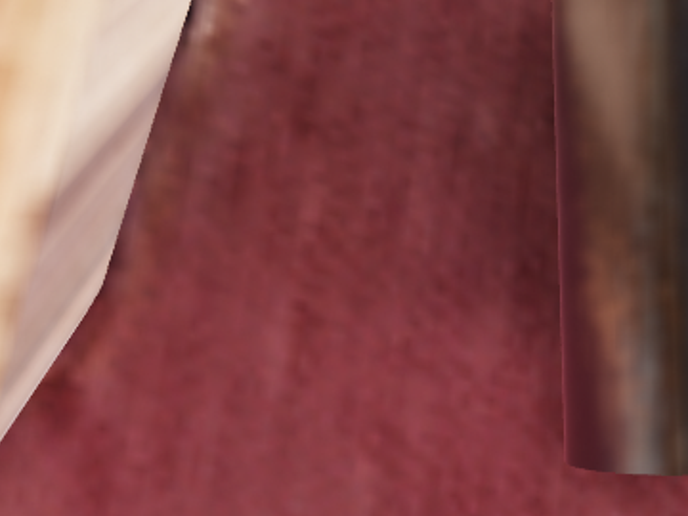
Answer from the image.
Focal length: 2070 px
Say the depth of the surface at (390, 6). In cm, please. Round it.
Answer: 14 centimetres.
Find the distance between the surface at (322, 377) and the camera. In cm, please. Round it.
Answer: 14 centimetres.
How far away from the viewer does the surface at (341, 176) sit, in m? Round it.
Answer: 0.14 metres.
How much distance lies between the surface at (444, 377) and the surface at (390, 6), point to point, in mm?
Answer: 26 millimetres.
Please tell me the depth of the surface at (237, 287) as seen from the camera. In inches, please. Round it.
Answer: 5 inches.
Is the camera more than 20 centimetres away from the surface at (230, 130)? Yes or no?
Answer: No.
